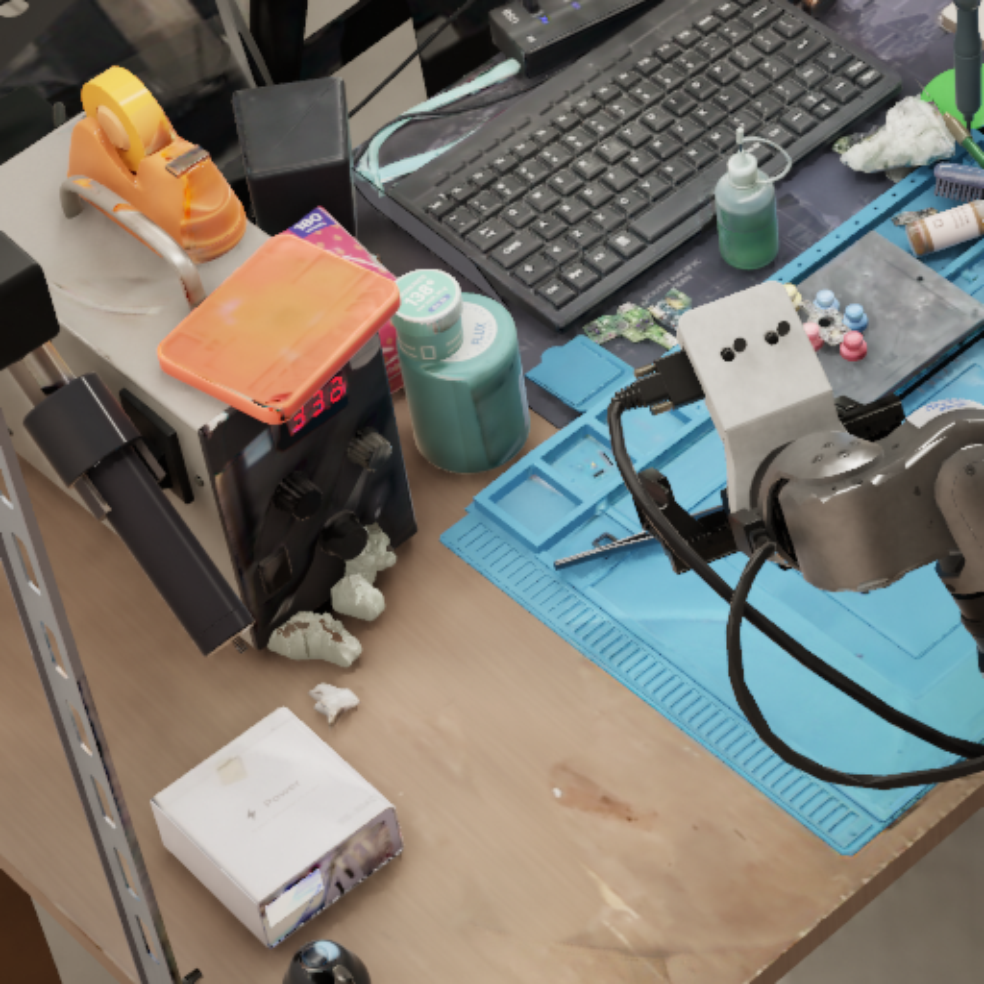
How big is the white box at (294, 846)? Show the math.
True span ≈ 9.3 cm
Opposite edges: (221, 747), (335, 901)
Span in pixels = √((335 − 221)² + (901 − 747)²) = 192 px
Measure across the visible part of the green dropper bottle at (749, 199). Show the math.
True span ≈ 3.3 cm
Opposite edges: (715, 194), (776, 203)
Span in pixels = √((776 − 715)² + (203 − 194)²) = 62 px
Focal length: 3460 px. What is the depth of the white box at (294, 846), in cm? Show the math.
Distance = focal length × true span ÷ span in pixels = 3460 × 9.3 ÷ 192 = 167.6 cm
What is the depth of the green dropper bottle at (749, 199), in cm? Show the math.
Distance = focal length × true span ÷ span in pixels = 3460 × 3.3 ÷ 62 = 184.2 cm
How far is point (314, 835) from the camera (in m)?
1.624
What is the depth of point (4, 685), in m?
1.761
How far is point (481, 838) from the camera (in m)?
1.661
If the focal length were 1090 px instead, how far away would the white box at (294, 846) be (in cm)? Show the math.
Distance = focal length × true span ÷ span in pixels = 1090 × 9.3 ÷ 192 = 52.8 cm
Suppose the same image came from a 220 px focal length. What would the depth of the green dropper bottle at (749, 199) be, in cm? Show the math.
Distance = focal length × true span ÷ span in pixels = 220 × 3.3 ÷ 62 = 11.7 cm
